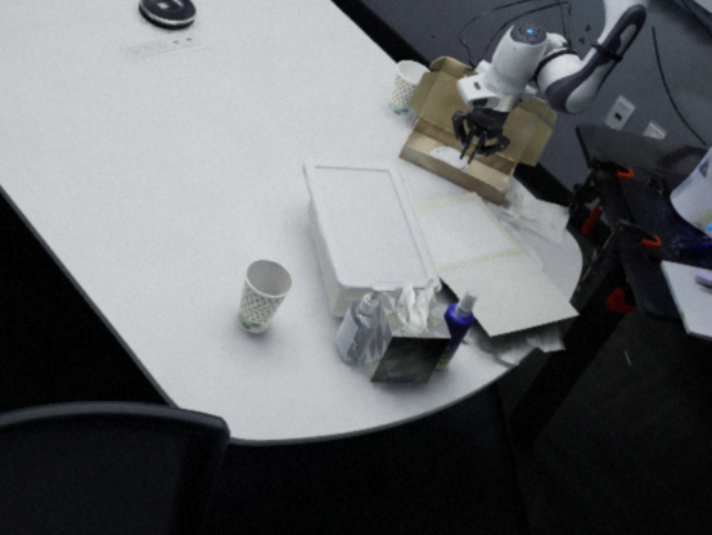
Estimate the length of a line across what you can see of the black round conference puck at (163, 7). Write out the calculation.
Actual size ≈ 13.5 cm
Opposite edges: (140, 0), (195, 18)
Size in the image = √((195 - 140)² + (18 - 0)²) = 58 px
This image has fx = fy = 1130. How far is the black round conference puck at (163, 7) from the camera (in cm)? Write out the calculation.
Depth = focal length · actual size / size in the image = 1130 · 13.5 / 58 = 263.0 cm
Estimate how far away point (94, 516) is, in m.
1.452
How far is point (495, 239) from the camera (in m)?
2.349
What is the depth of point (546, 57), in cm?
224.3
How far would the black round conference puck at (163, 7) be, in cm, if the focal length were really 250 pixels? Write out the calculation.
Depth = focal length · actual size / size in the image = 250 · 13.5 / 58 = 58.2 cm
